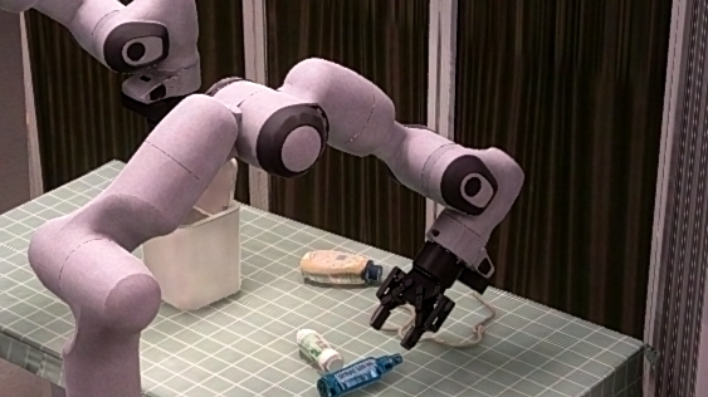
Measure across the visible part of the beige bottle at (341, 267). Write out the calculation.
Physical size ~ 11.5 cm
Edges: (300, 264), (364, 269)
Apparent size = sqrt((364 - 300)**2 + (269 - 264)**2) = 64 px
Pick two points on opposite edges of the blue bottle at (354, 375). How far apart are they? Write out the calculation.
Physical size ~ 13.5 cm
Edges: (318, 391), (392, 360)
Apparent size = sqrt((392 - 318)**2 + (391 - 360)**2) = 80 px
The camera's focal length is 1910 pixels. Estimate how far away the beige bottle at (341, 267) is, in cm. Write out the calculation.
Distance from the camera = focal length * physical size / apparent size = 1910 * 11.5 / 64 = 343.2 cm
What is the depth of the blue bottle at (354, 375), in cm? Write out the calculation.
Distance from the camera = focal length * physical size / apparent size = 1910 * 13.5 / 80 = 322.3 cm
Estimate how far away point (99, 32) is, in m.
3.057
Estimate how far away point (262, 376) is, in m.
3.110
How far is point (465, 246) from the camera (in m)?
3.014
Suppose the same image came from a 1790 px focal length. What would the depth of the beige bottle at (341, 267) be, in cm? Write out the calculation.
Distance from the camera = focal length * physical size / apparent size = 1790 * 11.5 / 64 = 321.6 cm
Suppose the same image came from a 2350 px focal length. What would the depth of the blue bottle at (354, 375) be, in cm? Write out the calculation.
Distance from the camera = focal length * physical size / apparent size = 2350 * 13.5 / 80 = 396.6 cm
